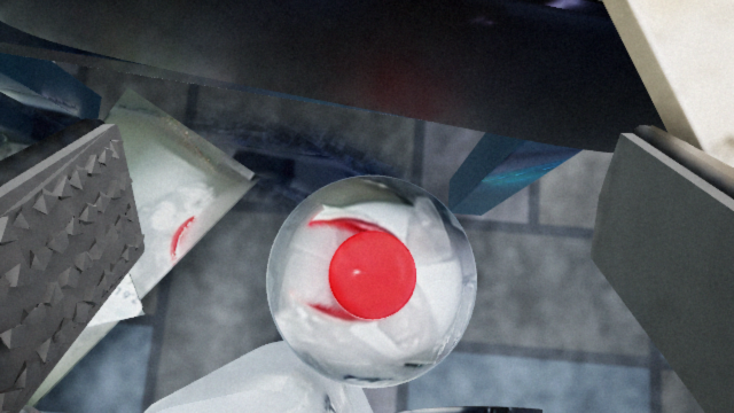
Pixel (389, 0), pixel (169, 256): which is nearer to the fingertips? Among pixel (389, 0) and pixel (169, 256), the end effector's fingertips are closer to pixel (389, 0).
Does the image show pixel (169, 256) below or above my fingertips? Pixel (169, 256) appears below the fingertips in the image.
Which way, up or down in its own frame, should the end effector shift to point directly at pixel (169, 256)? In the gripper's own frame, pointing straight at pixel (169, 256) requires the gripper to move down.
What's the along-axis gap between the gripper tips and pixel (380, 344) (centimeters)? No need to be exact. Moving straight along its axis, the tool tip reaches the level of pixel (380, 344) after 12 cm.
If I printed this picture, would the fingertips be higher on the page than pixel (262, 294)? Yes.
